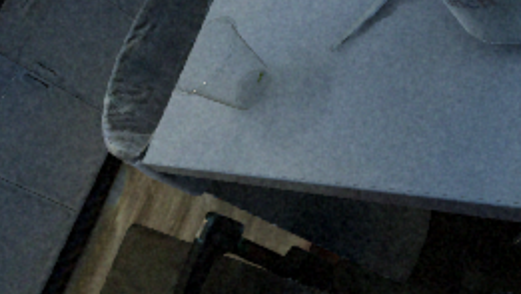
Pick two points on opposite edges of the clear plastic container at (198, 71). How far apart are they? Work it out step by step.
Actual size ≈ 10.5 cm
Edge pixels: (189, 40), (255, 105)
Apparent size = √((255 - 189)² + (105 - 40)²) = 93 px
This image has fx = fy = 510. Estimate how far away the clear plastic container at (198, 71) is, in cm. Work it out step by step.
Distance = focal length × actual size / apparent size = 510 × 10.5 / 93 = 57.6 cm
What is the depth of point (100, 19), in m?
2.262
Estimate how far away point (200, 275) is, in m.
0.348
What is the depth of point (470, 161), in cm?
33.3
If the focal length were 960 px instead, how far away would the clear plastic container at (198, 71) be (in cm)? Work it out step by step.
Distance = focal length × actual size / apparent size = 960 × 10.5 / 93 = 108.4 cm
